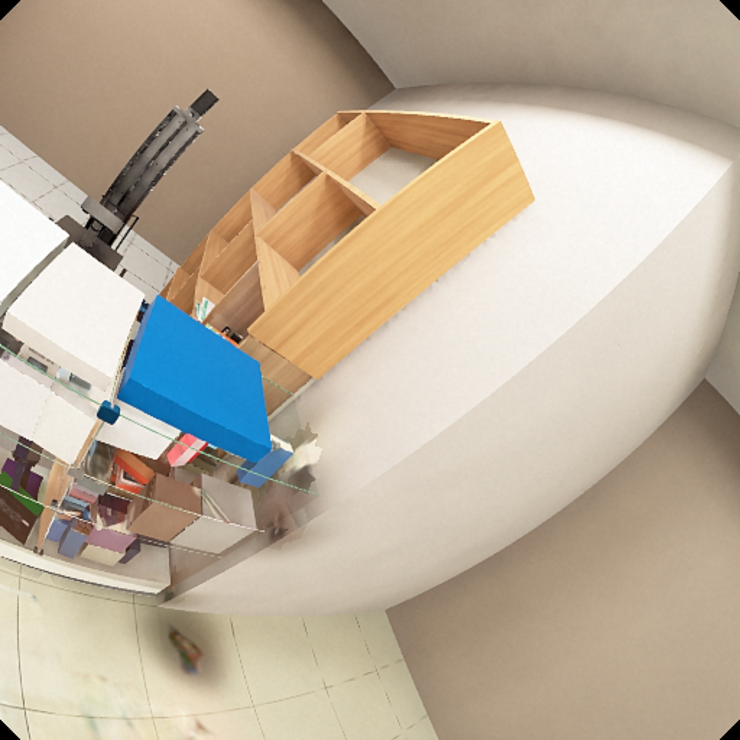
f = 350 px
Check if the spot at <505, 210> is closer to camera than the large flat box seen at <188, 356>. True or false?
false
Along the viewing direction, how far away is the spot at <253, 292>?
109.2 cm
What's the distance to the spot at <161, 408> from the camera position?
49.5 cm
